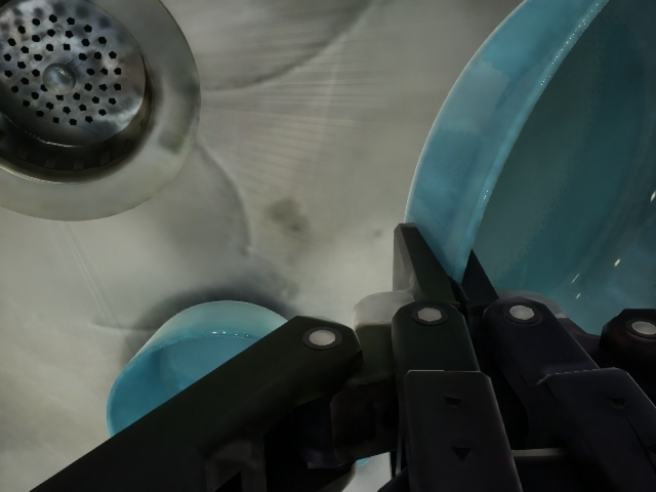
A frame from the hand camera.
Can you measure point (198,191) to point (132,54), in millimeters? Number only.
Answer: 61
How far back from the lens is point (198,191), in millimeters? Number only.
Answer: 328
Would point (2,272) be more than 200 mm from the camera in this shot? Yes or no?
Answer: yes
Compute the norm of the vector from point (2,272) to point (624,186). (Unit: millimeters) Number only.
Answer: 257
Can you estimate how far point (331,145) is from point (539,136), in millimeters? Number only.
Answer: 129
